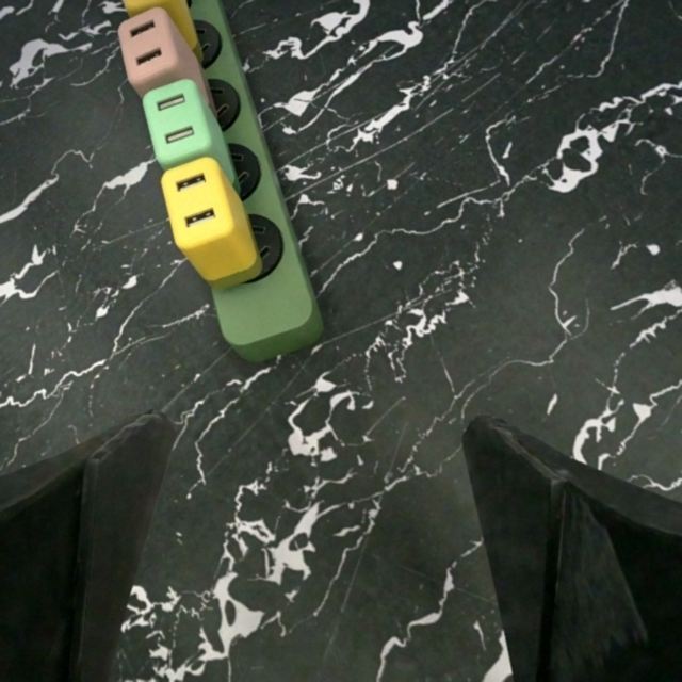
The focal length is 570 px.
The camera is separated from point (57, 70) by 36.8cm.
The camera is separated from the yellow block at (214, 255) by 23.9cm.
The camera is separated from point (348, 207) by 31.2cm.
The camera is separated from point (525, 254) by 29.1cm.
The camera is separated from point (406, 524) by 25.9cm.
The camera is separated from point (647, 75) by 31.3cm.
